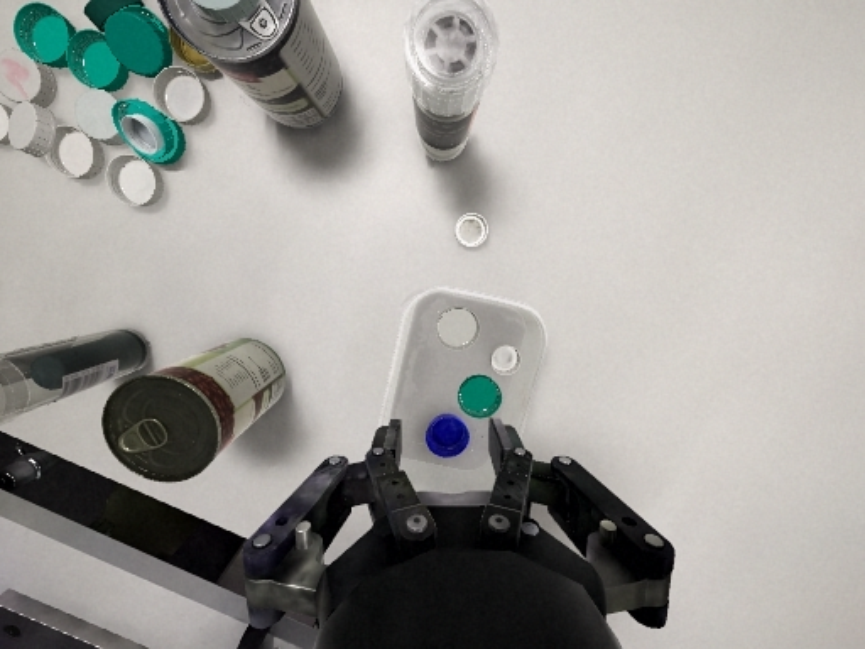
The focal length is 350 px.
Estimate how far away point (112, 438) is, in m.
0.231
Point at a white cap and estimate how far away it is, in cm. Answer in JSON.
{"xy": [27, 132], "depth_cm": 27.4}
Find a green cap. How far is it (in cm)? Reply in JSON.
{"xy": [487, 392], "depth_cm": 33.6}
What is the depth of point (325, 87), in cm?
25.8
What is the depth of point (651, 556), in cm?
10.6
